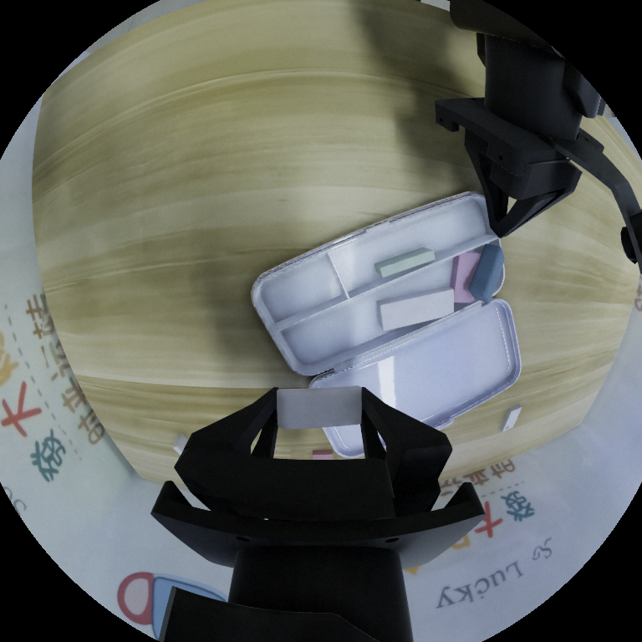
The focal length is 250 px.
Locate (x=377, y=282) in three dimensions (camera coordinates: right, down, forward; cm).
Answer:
(4.1, -2.8, 17.6)

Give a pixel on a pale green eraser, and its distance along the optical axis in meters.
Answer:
[392,268], 0.161 meters

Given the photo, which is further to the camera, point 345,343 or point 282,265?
point 345,343

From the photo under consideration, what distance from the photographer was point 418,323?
0.191 m

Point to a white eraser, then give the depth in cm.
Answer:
[340,399], 14.0 cm

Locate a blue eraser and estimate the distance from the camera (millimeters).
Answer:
(488, 265), 157 millimeters

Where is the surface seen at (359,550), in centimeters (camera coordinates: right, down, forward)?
(1.0, 6.1, 4.6)

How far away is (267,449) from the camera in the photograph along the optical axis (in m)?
0.121

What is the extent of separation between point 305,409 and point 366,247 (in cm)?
11.7

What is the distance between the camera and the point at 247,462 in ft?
0.221

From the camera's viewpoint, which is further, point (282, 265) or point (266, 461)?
point (282, 265)

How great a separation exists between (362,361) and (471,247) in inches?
4.97

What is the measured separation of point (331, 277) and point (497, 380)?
19.6 centimetres

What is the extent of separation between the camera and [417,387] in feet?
0.676

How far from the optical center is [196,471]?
2.47 inches

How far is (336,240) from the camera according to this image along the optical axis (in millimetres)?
159

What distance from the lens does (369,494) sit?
5.7 centimetres

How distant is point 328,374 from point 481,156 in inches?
7.78

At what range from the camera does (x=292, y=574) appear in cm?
3.8

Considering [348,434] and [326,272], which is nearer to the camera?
[326,272]
